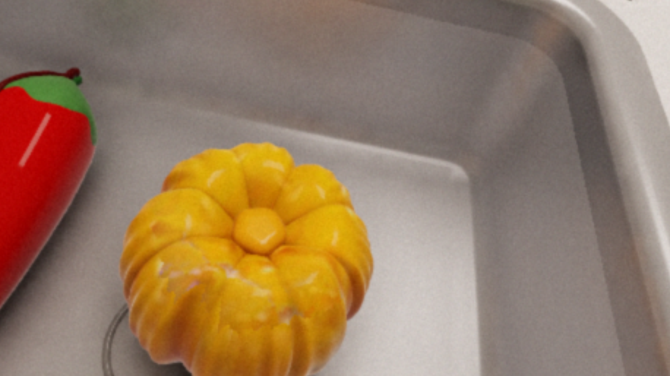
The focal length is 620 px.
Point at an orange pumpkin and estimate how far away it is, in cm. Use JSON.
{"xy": [294, 261], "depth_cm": 13.0}
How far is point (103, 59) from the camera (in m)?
0.197
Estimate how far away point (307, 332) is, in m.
0.124
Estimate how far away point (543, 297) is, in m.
0.152
